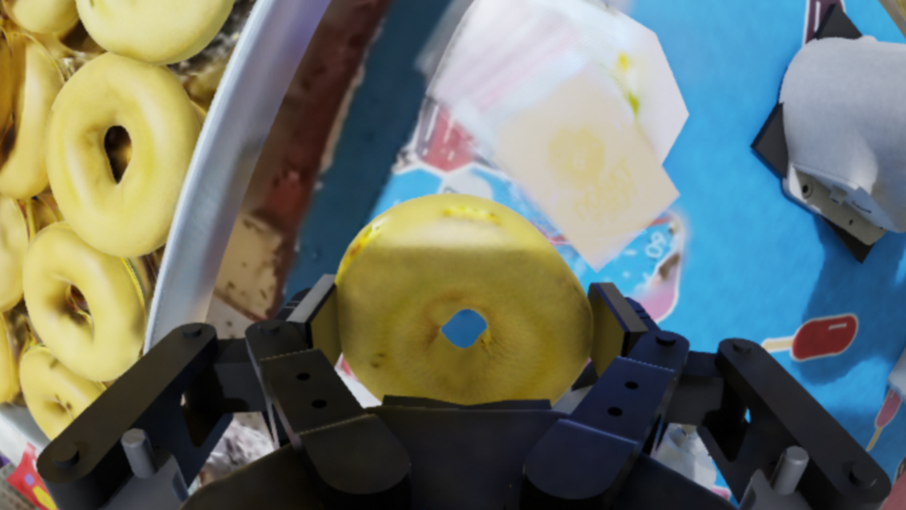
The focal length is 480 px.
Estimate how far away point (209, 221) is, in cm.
18.6
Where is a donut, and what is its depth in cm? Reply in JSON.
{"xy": [105, 354], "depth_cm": 15.7}
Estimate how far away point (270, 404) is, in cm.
7.8
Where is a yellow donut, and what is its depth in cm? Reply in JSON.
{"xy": [448, 275], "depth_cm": 12.5}
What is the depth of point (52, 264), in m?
0.150
